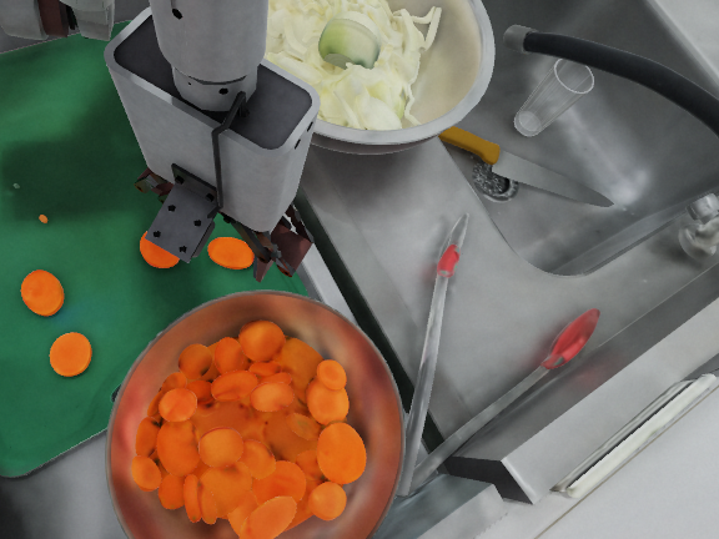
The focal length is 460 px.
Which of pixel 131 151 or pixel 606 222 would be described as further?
pixel 606 222

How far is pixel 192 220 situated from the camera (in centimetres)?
24.5

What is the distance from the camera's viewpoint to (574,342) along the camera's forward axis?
49.5 centimetres

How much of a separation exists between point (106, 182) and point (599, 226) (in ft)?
2.714

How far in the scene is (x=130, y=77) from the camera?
0.604 feet

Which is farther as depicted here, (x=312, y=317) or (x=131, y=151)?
(x=131, y=151)

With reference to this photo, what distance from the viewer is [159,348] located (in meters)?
0.369

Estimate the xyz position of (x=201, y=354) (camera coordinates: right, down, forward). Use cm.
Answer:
(-14.2, 7.7, 40.9)

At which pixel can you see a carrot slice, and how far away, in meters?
(282, 509), 0.366 meters

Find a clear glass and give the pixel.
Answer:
(572, 77)

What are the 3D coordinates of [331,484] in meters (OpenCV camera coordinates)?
(-0.025, 0.187, 0.401)

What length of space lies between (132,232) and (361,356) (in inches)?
10.44

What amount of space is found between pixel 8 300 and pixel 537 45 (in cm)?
60.2

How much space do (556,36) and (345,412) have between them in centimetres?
44.8

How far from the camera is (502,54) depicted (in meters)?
0.883

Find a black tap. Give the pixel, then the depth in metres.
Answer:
[633, 70], 0.455 metres

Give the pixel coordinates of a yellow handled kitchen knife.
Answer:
(521,171)

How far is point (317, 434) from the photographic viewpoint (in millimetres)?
423

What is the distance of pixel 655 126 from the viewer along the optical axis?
0.854m

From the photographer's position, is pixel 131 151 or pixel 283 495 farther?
pixel 131 151

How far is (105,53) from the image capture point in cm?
18.5
